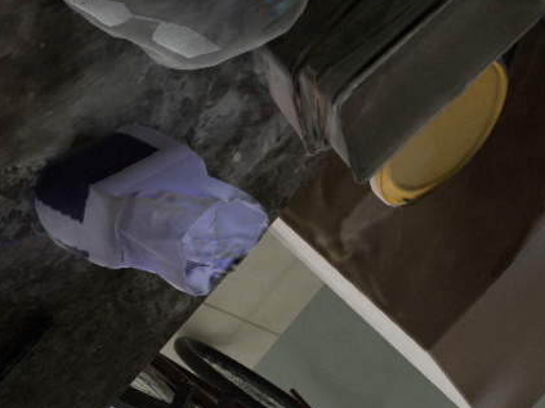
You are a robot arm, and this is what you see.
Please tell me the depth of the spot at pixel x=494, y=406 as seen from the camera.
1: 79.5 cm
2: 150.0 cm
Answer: 2
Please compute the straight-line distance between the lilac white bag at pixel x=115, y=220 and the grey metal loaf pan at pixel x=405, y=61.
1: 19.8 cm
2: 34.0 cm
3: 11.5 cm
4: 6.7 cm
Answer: 2
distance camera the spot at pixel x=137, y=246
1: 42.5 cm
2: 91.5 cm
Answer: 2
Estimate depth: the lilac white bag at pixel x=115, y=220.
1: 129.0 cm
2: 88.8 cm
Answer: 2
